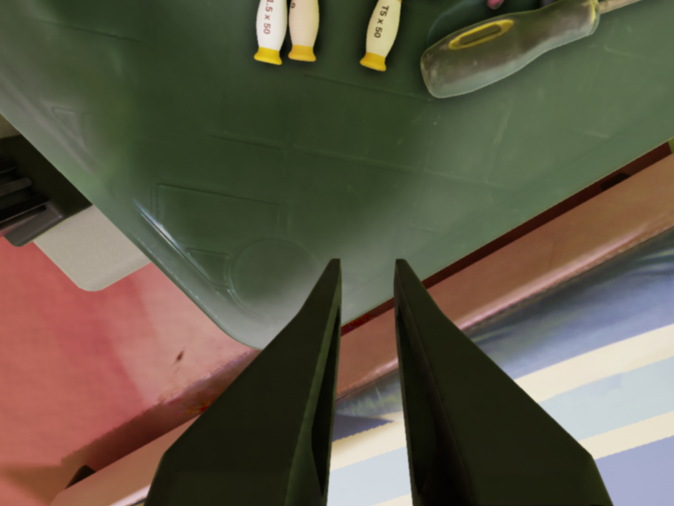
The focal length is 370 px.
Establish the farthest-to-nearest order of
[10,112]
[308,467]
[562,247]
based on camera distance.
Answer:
1. [562,247]
2. [10,112]
3. [308,467]

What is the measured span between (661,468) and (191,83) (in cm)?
101.7

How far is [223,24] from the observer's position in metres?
0.197

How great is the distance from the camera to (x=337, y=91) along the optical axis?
0.209m

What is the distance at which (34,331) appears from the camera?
3.812 feet

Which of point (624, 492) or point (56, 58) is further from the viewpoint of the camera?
point (624, 492)

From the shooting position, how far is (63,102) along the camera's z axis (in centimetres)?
22.0

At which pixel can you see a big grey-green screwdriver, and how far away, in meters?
(473, 60), 0.171 meters

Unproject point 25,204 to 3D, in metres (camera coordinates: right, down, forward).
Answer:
(-0.493, -0.081, 0.621)

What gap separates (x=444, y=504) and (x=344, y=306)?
0.690 feet

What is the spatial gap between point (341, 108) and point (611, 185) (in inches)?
36.40

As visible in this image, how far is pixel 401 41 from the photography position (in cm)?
19.6

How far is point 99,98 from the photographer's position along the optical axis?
0.218m

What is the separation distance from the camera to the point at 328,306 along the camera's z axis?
0.094 meters

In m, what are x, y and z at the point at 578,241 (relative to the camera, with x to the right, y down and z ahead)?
(0.487, -0.025, 0.718)

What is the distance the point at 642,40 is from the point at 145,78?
0.921 feet

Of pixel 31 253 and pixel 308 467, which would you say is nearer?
pixel 308 467

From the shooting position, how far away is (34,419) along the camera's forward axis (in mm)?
1326
